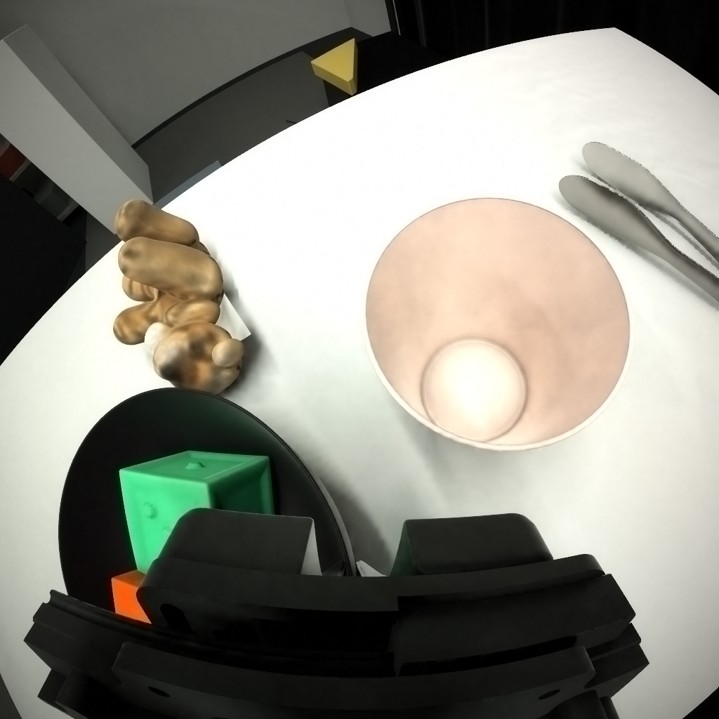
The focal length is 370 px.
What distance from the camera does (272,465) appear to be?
0.617 feet

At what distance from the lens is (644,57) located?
0.274 m

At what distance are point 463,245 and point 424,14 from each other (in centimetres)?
142.2

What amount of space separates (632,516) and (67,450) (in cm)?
42.7

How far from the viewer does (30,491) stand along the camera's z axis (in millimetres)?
252

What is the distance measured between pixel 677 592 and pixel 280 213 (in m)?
0.388

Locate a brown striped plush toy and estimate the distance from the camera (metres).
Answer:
(170, 331), 0.201 metres

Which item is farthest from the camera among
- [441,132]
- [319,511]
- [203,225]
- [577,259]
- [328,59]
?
[328,59]

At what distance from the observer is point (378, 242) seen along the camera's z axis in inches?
9.74

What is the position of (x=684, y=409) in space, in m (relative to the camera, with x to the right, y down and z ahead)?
(0.202, 0.031, 0.169)

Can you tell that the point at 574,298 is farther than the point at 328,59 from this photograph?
No

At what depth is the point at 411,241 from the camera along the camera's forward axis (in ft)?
0.414

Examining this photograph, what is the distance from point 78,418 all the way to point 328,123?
0.354m

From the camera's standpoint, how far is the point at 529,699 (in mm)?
24

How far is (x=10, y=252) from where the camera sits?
3.689 feet

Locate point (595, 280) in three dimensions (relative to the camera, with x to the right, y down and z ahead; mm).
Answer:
(82, -27, 110)

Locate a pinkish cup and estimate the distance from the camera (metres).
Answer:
[518,324], 0.175 metres

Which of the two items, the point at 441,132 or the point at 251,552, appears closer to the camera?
the point at 251,552

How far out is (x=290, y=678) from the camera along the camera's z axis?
0.025 metres
